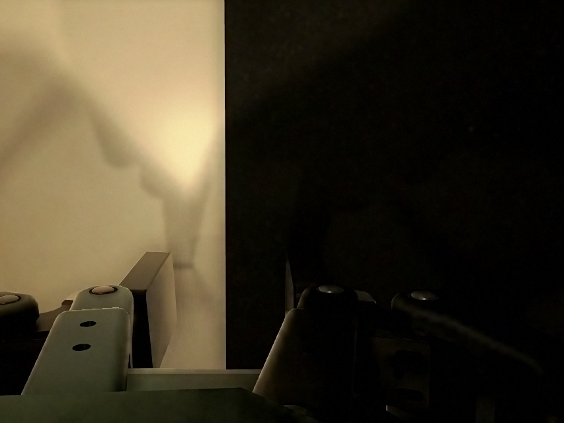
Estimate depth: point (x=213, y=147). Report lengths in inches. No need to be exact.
6in
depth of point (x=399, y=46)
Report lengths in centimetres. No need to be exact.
16cm
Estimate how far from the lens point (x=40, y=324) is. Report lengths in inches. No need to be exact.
4in
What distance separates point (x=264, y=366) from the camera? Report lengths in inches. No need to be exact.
3in
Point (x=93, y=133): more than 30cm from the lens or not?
nope
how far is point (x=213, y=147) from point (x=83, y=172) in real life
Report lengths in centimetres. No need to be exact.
4cm
